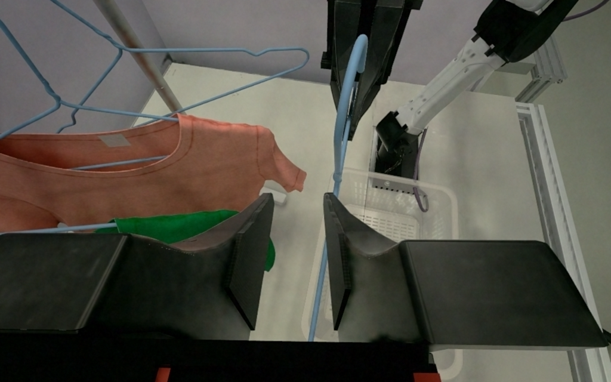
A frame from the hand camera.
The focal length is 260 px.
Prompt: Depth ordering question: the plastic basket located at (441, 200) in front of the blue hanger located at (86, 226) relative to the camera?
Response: No

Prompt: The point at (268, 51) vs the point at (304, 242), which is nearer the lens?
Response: The point at (268, 51)

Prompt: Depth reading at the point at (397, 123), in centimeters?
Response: Approx. 57.1cm

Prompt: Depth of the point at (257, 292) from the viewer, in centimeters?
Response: Approx. 11.9cm

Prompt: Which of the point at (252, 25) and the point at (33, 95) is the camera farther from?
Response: The point at (252, 25)

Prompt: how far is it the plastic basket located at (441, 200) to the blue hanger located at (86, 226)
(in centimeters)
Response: Approx. 59.6cm

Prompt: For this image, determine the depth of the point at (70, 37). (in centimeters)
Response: Approx. 59.6cm

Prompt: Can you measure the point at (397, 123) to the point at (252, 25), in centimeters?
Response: Approx. 54.2cm

